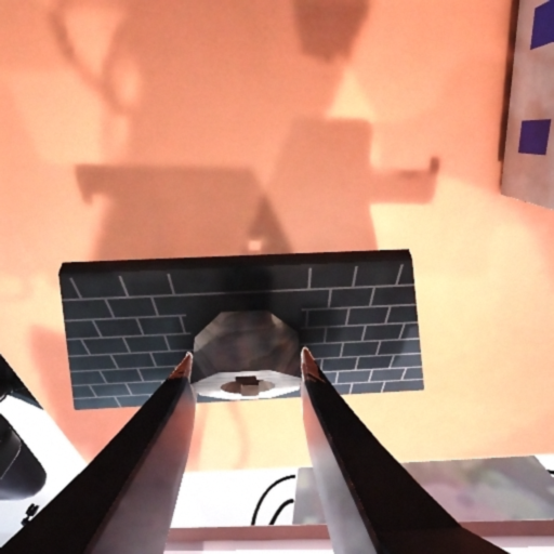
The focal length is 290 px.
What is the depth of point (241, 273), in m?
0.087
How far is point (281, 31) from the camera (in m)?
0.125
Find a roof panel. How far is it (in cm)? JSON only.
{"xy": [218, 322], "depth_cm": 9.4}
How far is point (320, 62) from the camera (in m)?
0.129
